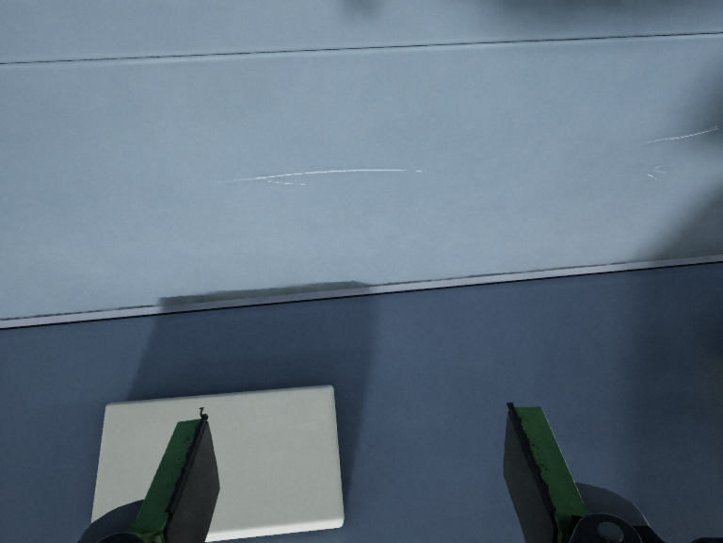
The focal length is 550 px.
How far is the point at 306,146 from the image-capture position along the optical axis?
1.322 ft

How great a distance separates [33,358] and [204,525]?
49.3cm

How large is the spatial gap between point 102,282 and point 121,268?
0.033 m

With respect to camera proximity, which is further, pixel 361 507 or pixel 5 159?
pixel 361 507

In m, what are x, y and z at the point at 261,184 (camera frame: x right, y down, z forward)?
(-0.078, -0.068, 0.432)

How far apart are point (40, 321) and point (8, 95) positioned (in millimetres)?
299

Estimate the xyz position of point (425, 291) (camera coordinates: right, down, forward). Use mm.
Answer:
(70, 22, 603)

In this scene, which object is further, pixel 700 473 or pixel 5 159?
pixel 700 473

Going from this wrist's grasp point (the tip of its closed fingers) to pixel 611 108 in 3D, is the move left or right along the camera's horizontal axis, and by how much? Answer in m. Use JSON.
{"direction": "right", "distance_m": 0.186}

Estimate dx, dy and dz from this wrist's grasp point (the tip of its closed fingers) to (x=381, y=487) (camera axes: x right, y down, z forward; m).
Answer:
(0.019, 0.153, 0.340)

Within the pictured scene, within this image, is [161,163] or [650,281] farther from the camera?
[650,281]

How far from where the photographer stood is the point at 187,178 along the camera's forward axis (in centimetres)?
41.6

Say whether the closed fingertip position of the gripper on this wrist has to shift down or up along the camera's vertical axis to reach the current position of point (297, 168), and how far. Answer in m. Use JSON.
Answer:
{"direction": "up", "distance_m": 0.120}

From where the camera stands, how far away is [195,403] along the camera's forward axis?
0.488m

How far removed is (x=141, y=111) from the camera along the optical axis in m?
0.355

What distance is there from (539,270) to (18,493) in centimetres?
55.4

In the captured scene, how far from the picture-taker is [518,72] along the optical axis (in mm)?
369

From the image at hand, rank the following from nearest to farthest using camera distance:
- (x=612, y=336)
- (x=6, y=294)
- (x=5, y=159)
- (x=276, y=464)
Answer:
(x=5, y=159)
(x=276, y=464)
(x=6, y=294)
(x=612, y=336)

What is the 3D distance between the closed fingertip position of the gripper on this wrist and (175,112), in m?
0.275

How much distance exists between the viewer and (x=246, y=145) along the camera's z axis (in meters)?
0.394

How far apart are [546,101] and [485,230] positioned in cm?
16.3

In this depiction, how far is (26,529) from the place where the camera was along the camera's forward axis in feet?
1.533

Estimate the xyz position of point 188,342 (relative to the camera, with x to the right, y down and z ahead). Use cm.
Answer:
(-17.4, 7.2, 55.8)

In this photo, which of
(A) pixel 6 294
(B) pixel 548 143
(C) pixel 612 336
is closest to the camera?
(B) pixel 548 143

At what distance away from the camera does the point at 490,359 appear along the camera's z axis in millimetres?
568

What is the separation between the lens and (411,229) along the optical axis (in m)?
0.517

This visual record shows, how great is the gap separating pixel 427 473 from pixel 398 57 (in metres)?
0.360
